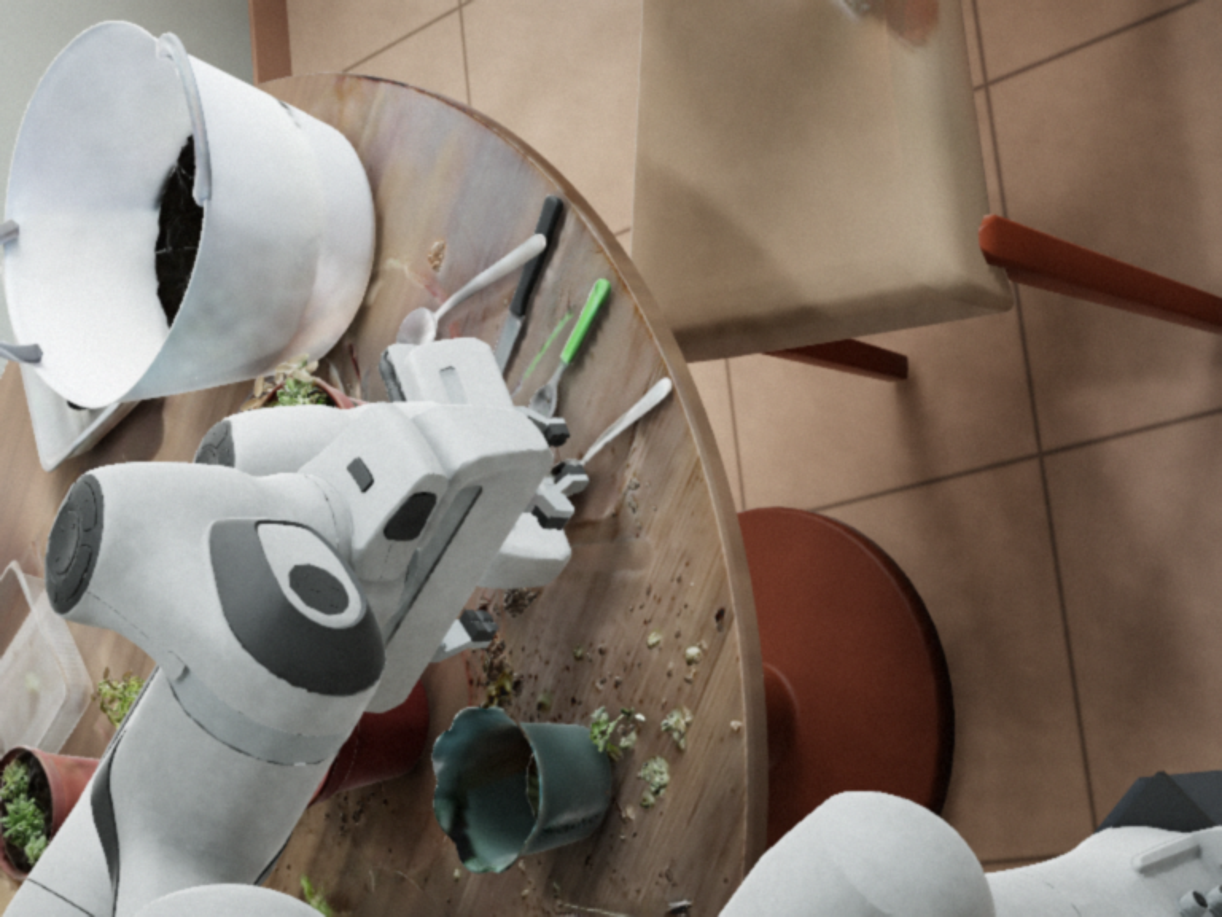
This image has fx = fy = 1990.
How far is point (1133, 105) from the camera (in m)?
2.10
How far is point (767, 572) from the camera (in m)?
2.36
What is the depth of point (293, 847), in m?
1.78
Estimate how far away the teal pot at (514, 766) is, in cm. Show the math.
True span ≈ 13.2 cm
Opposite edges: (435, 790), (610, 790)
Apparent span = 610 - 435 = 175 px
Distance from the camera = focal length × true span / apparent span = 1990 × 13.2 / 175 = 150.1 cm
